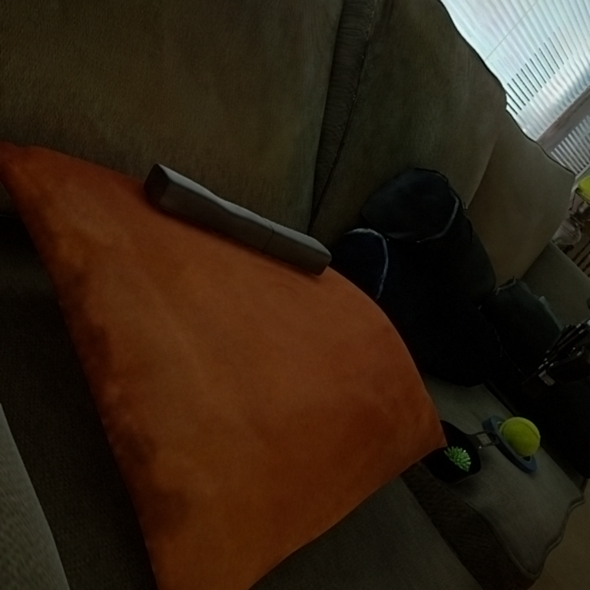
Q1. How far is the orange pillow at 264,439 from where the picture was taken?
1. 6.0cm
2. 11.2cm
3. 20.8cm
4. 38.5cm
A1. 4

Q2. How far is the long grey box at 290,252 from where the picture was taken?
1. 76.8cm
2. 53.6cm
A2. 2

Q3. How far is the point at 73,337 from where the picture was taken?
1. 11.7cm
2. 20.9cm
3. 37.4cm
A3. 3

